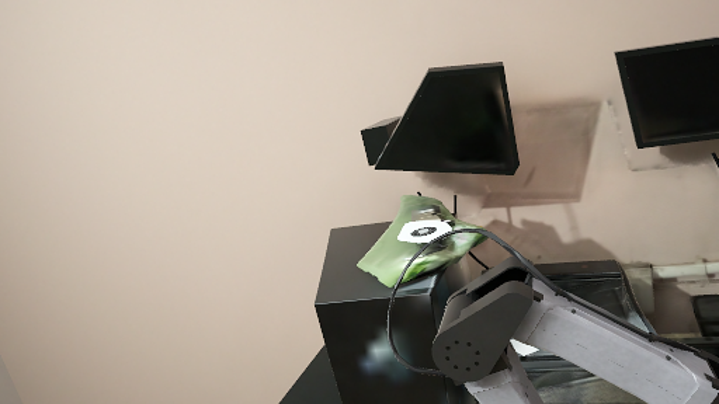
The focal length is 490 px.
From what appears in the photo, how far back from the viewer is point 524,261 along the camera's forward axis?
1.635 feet

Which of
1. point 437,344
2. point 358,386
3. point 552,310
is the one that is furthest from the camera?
point 358,386

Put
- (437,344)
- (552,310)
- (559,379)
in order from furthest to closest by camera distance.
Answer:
(559,379) > (437,344) > (552,310)

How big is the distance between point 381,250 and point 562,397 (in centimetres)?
35.9

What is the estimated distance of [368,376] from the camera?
75.1 centimetres

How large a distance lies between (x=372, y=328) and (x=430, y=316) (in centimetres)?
9.3

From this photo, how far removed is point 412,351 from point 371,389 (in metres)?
0.10

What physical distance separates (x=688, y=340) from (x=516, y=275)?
2.033 ft

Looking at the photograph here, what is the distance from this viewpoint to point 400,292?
70.5cm

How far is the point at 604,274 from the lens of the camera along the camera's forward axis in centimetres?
92.0

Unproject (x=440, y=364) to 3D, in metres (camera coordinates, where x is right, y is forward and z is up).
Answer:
(0.084, 0.507, -0.169)

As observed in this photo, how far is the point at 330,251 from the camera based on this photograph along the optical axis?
3.184 feet

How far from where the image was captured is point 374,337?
28.67 inches

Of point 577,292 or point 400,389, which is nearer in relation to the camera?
point 400,389

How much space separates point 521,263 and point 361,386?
0.38 m

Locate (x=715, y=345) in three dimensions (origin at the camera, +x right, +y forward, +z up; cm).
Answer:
(65.0, 88.8, -26.3)

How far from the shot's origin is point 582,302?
48.2 centimetres

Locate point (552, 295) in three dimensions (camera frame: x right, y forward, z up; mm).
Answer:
(193, 485, -93)

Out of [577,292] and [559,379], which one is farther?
[577,292]

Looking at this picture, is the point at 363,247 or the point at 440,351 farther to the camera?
the point at 363,247

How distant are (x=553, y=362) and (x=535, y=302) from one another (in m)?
0.31

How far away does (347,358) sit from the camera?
29.65 inches

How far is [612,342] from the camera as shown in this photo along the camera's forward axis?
0.46m
